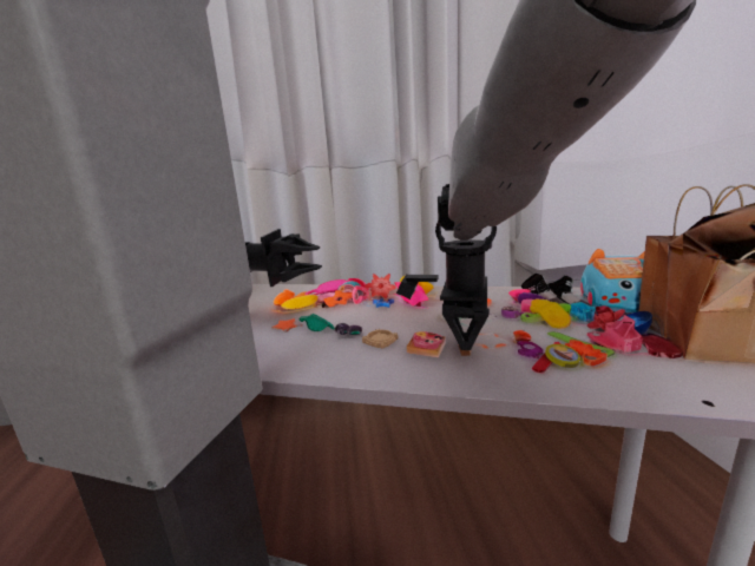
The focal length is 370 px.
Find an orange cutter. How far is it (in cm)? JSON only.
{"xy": [573, 343], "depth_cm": 59.9}
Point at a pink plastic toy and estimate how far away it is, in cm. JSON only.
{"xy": [627, 333], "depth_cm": 57.8}
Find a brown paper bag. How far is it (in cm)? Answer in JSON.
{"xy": [652, 304], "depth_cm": 63.3}
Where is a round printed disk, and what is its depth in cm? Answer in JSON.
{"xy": [553, 351], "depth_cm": 56.9}
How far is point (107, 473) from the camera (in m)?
0.318
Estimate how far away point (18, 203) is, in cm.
25.2
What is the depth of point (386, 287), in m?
0.900
